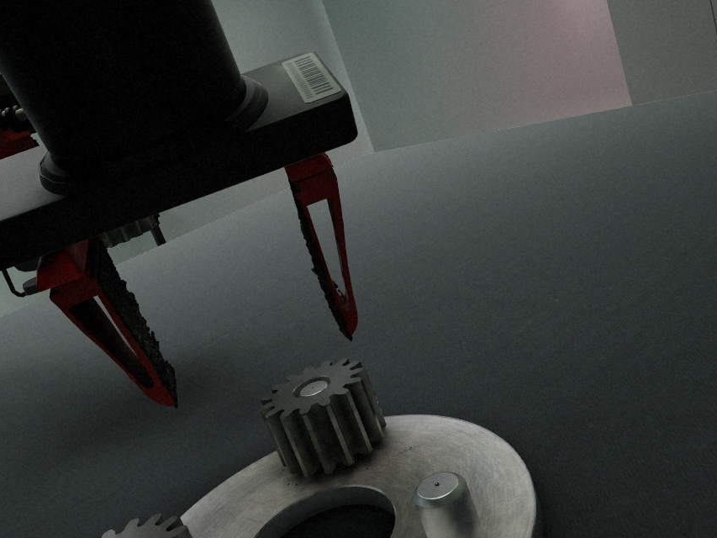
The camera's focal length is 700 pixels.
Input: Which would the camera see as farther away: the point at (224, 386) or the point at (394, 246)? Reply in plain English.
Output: The point at (394, 246) is more distant.
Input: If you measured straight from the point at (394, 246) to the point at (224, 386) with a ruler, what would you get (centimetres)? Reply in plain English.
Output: Estimated: 20.7 centimeters.
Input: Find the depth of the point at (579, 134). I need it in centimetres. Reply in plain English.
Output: I'd say 72.2 centimeters.
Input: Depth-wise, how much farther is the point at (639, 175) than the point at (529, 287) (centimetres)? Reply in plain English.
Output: It's 12.7 centimeters farther away.
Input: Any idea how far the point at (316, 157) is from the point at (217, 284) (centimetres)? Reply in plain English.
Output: Estimated: 45.7 centimeters.
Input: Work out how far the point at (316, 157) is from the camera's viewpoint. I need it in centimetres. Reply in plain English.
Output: Approximately 21.2 centimeters.
